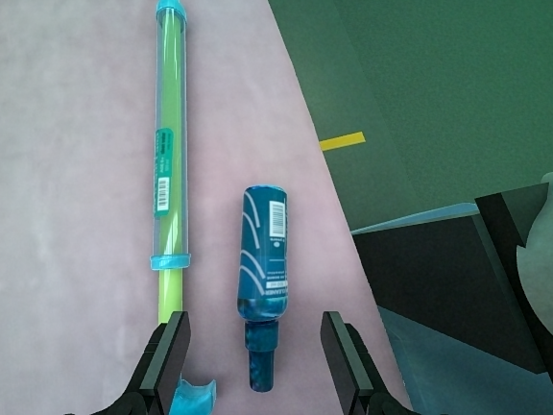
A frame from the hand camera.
### Let me know the depth of the long toy located at column 171, row 122.
A. 0.284 m B. 0.186 m C. 0.121 m
B.

### Of the blue spray bottle located at column 265, row 231 and the point at column 348, row 316, which one is farther from the camera?
A. the blue spray bottle located at column 265, row 231 B. the point at column 348, row 316
B.

### What distance is there between the point at column 204, row 311 and the point at column 258, row 181?
A. 0.130 m B. 0.060 m C. 0.284 m D. 0.619 m
A.

### Which object lies further away from the lens, the point at column 383, row 264 or the point at column 204, row 311?
A. the point at column 383, row 264 B. the point at column 204, row 311
A.

